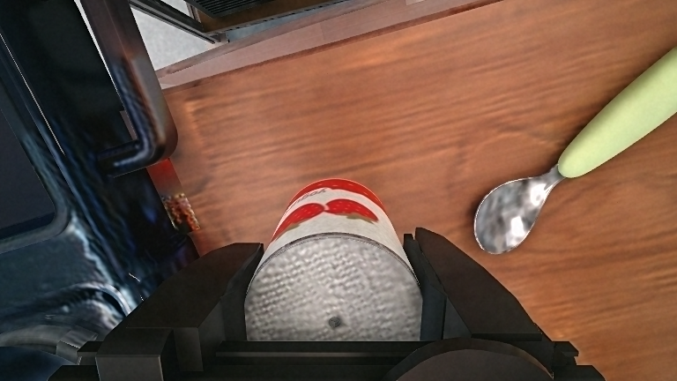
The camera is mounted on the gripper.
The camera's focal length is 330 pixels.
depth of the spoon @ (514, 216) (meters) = 0.172
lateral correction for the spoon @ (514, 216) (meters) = right 0.093
